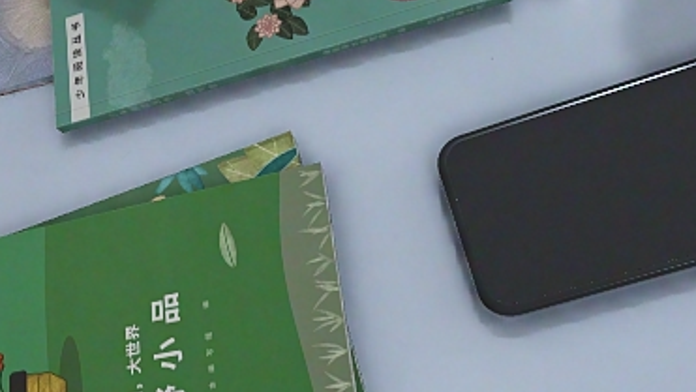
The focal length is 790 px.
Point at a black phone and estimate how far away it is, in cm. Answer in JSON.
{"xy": [522, 179], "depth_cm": 32.2}
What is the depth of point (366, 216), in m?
0.35
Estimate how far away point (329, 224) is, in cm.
34.0
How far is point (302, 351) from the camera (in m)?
0.33
